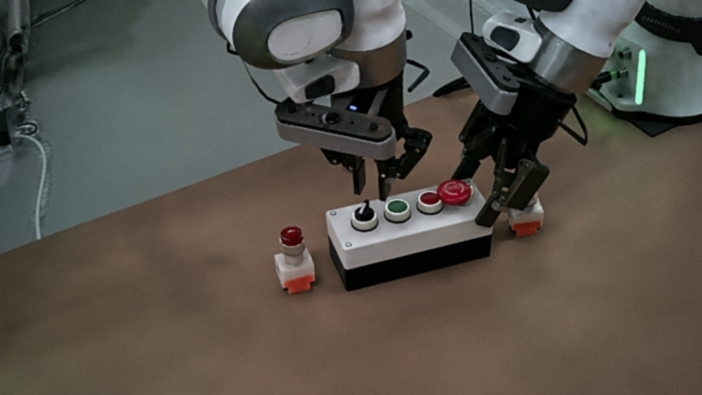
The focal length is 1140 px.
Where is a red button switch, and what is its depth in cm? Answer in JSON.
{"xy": [290, 261], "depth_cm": 127.2}
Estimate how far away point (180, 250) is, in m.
1.357
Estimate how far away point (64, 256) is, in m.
1.357
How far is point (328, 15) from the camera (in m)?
1.001
